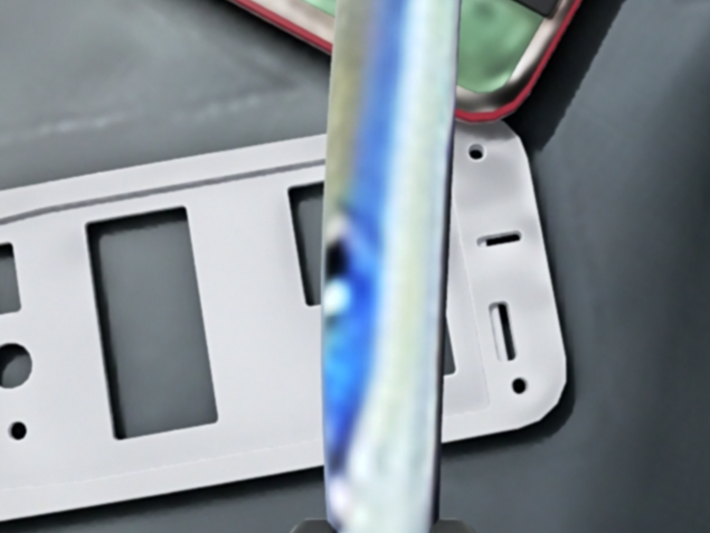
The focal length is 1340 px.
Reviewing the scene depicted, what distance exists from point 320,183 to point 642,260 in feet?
0.171

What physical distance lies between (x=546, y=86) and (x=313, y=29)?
0.039 metres

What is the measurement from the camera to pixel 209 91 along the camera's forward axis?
21.5cm

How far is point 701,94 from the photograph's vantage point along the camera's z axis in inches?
8.31

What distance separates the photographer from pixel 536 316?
203 mm

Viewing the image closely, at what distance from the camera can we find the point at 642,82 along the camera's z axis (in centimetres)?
21.2

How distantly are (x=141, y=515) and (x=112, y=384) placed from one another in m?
0.021

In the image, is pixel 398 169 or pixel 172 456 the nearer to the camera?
pixel 398 169

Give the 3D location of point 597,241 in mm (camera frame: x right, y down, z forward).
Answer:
(38, -4, 210)

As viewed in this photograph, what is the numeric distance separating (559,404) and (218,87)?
74mm

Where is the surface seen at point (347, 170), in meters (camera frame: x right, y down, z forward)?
(-0.001, -0.008, 0.112)

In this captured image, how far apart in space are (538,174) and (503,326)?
2.5cm

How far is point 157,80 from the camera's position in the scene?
21.5 centimetres

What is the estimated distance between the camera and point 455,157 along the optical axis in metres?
0.206

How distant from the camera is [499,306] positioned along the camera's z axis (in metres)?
0.209

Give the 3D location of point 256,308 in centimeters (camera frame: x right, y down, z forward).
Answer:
(-1.5, 0.6, 20.7)

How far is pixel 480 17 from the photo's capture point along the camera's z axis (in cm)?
20.3

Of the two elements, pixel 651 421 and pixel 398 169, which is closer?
pixel 398 169

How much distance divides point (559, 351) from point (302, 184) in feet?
0.155

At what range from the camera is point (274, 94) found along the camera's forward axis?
214mm
